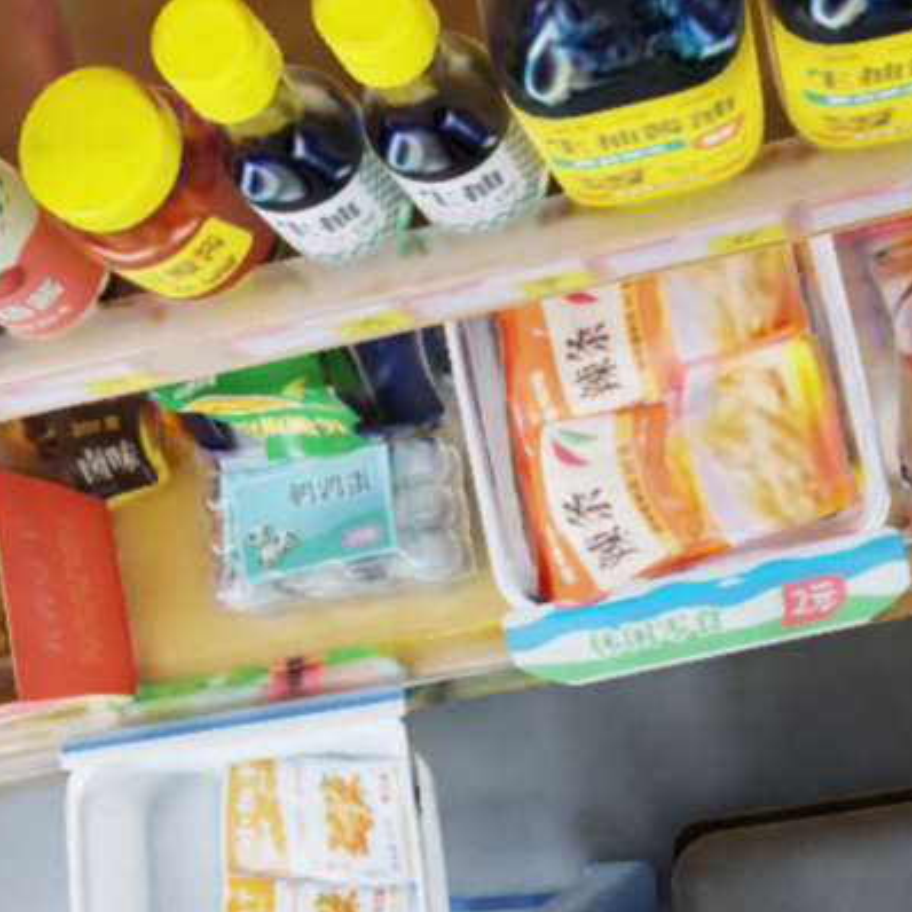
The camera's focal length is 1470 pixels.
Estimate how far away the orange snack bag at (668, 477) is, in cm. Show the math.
Real size: about 17.3 cm
Endpoints: (531, 517), (840, 429)
Apparent size = sqrt((840 - 531)^2 + (517 - 429)^2) = 321 px
Distance = focal length * real size / apparent size = 1470 * 17.3 / 321 = 79.2 cm
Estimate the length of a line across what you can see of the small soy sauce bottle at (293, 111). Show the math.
Real size: about 4.8 cm
Endpoints: (220, 159), (338, 83)
Apparent size = sqrt((338 - 220)^2 + (159 - 83)^2) = 140 px
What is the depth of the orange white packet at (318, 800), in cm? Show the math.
Real size: about 7.4 cm
Endpoints: (318, 756), (318, 879)
Apparent size = 879 - 756 = 123 px
Distance = focal length * real size / apparent size = 1470 * 7.4 / 123 = 88.4 cm
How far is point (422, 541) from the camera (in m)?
0.819
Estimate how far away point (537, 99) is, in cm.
44.2
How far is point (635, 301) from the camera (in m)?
0.788
